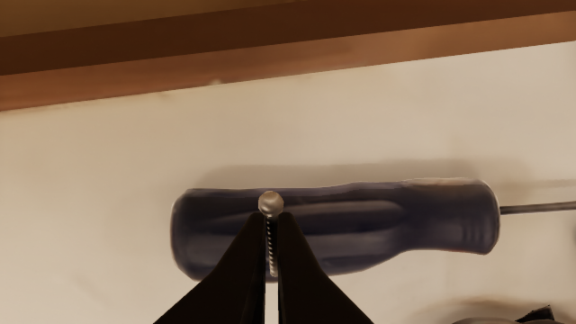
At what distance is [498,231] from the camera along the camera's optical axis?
0.203 metres

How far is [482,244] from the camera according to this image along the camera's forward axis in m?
0.202

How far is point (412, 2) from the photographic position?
0.676ft

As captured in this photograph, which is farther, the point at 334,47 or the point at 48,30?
the point at 48,30

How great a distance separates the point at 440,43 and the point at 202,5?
0.889 meters

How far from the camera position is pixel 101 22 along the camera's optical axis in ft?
3.459

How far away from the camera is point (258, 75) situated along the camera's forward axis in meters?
0.199

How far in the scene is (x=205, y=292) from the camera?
10.7cm

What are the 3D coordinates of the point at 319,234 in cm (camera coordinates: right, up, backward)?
(1.0, -2.3, -20.1)

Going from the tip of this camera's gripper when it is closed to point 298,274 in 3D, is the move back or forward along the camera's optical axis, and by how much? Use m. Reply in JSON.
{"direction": "back", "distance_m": 0.039}

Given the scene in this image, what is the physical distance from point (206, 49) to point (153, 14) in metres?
0.893

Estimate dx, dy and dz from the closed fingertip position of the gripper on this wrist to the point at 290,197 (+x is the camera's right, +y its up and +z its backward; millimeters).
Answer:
(5, 6, -55)

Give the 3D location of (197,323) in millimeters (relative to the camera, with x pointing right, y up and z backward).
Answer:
(-14, -25, -96)

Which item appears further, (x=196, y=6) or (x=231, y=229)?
(x=196, y=6)

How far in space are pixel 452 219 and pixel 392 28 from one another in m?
0.063

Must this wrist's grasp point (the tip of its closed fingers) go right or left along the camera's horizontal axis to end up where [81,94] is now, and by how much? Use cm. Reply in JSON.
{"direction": "left", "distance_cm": 6.3}

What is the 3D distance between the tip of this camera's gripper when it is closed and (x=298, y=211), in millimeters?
51

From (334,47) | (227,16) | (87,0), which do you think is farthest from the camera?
(87,0)

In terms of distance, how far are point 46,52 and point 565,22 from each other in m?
0.165

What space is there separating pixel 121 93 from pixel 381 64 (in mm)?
84

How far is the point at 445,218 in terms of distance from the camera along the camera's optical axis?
0.657 feet

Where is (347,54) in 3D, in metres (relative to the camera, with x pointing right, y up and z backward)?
(0.018, 0.033, -0.195)

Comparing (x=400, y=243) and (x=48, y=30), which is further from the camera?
(x=48, y=30)

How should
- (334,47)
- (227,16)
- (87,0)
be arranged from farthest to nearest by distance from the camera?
1. (87,0)
2. (227,16)
3. (334,47)

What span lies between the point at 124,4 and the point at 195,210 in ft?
2.971

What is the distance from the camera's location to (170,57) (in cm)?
19.7

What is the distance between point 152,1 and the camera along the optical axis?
1031mm
